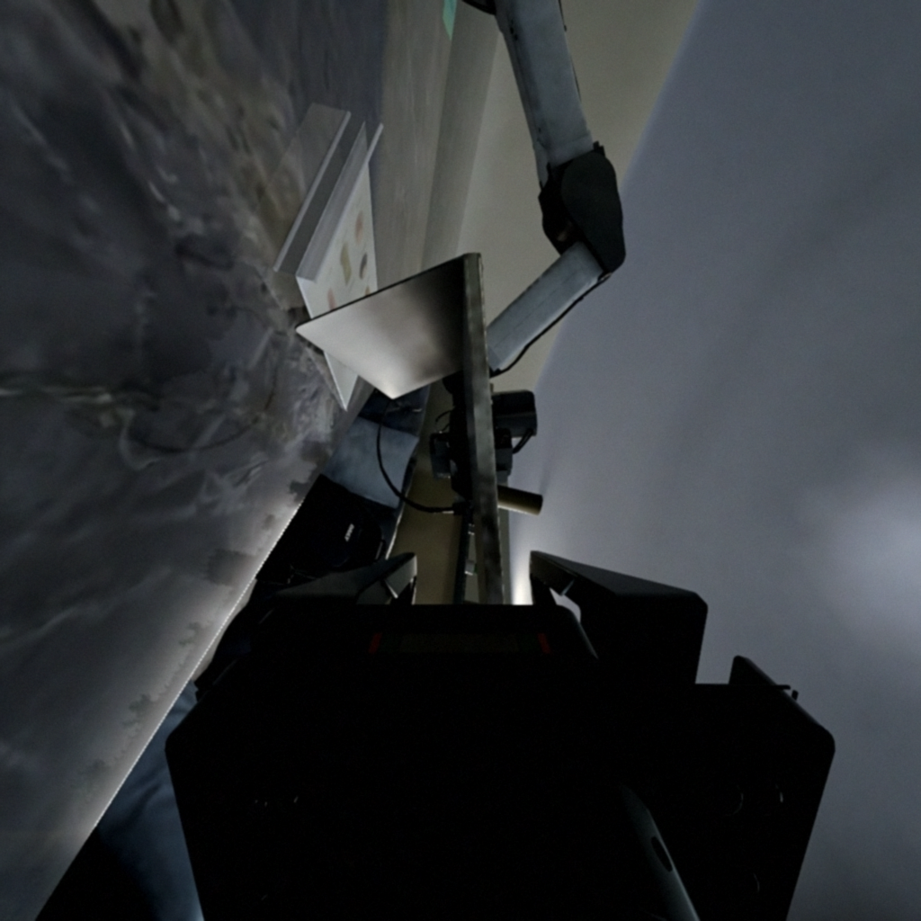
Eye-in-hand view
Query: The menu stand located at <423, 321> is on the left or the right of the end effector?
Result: left
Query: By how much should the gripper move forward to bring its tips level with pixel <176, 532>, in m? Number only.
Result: 0.091
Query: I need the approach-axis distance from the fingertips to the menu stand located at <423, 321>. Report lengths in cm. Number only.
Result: 7.8
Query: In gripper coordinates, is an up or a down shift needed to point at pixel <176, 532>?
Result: down
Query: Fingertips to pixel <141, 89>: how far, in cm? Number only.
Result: 27.4
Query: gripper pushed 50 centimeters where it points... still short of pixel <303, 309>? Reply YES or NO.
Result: NO.
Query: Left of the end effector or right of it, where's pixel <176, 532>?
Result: left
